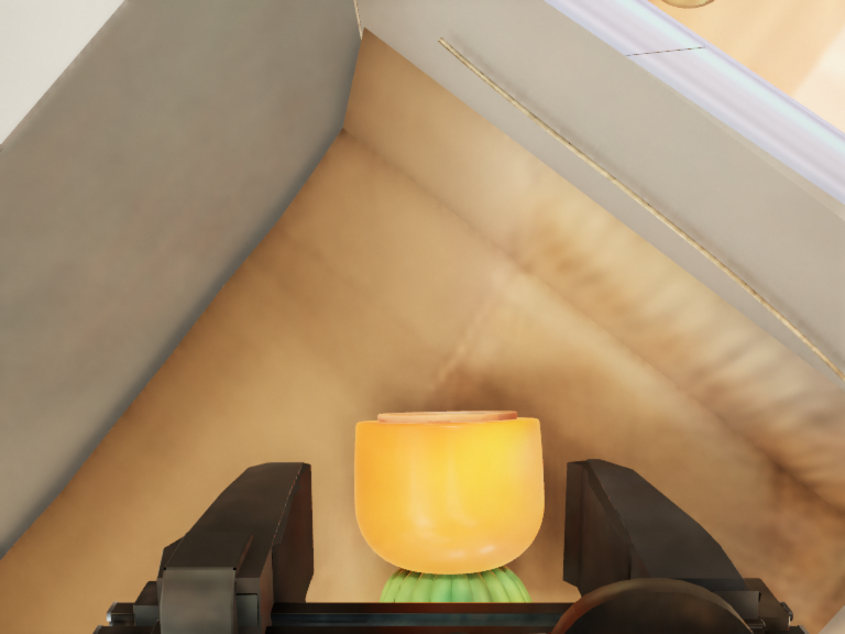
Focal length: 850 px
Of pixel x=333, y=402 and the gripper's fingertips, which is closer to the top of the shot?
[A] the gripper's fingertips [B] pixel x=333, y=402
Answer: B
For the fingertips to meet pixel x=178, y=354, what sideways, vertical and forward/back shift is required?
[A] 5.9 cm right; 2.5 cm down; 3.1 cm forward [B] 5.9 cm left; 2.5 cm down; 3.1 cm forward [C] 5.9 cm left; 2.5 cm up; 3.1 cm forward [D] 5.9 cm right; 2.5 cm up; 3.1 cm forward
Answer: C
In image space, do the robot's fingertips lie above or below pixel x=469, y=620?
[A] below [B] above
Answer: B
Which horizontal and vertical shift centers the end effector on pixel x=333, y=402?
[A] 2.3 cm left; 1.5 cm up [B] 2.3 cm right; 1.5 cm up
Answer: A
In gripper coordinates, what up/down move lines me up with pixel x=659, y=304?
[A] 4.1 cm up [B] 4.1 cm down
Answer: A
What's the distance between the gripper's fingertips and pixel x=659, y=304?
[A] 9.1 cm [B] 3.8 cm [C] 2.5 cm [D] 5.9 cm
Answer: D
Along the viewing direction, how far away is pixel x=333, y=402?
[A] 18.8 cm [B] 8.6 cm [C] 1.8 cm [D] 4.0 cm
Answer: A
